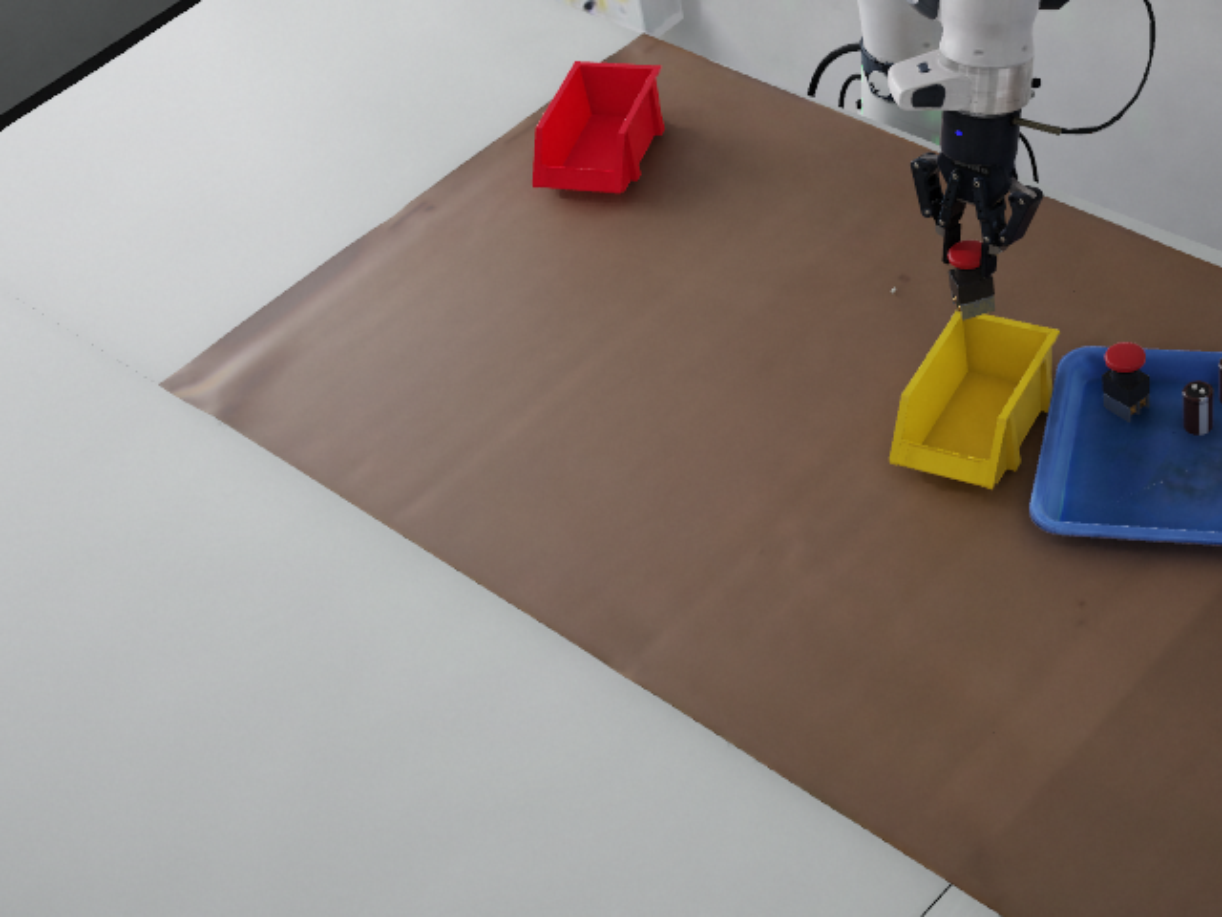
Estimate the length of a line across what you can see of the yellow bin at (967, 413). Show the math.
Actual span: about 13.9 cm
Edge pixels: (910, 380), (1038, 412)
Span in pixels = sqrt((1038 - 910)^2 + (412 - 380)^2) = 132 px
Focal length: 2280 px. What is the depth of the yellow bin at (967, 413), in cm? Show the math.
Distance from the camera = focal length * actual span / span in pixels = 2280 * 13.9 / 132 = 240.1 cm
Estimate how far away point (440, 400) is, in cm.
245.7
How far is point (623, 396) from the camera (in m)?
2.419
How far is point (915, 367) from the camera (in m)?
2.386
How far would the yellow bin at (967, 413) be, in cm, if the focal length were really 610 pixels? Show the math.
Distance from the camera = focal length * actual span / span in pixels = 610 * 13.9 / 132 = 64.2 cm
